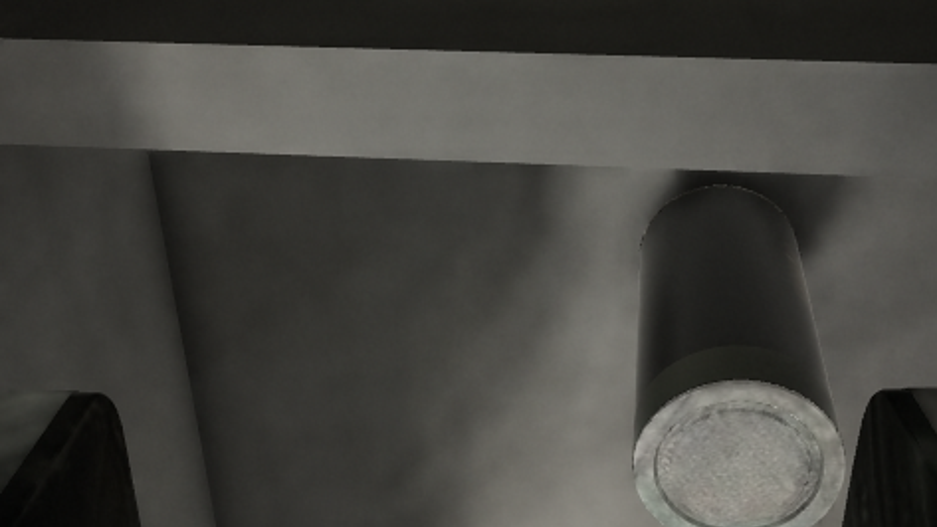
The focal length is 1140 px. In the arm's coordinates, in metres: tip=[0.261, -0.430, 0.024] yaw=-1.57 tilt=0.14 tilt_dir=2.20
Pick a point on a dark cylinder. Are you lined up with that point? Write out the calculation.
Dark cylinder: at (706, 290)
Spot straight below the gripper: (565, 100)
Error right in the image ≈ 0.027 m
Error up in the image ≈ -0.063 m
Image right, in the arm's axes = (cos(yaw), sin(yaw)) = (cos(-1.57), sin(-1.57)) = (0.001, -1.000)
Image up, in the arm's axes = (-sin(yaw), cos(yaw)) = (1.000, 0.001)
Move = error right · image right + error up · image up = 0.027 · (0.001, -1.000) + (-0.063) · (1.000, 0.001) = (-0.063, -0.027) m
New position = tip + move = (0.261, -0.430) + (-0.063, -0.027) = (0.198, -0.457) m
Length of the move = √((-0.063)² + (-0.027)²) = 0.069 m
Lined up (within 0.02 m)? 0.069 ≥ 0.02, so no
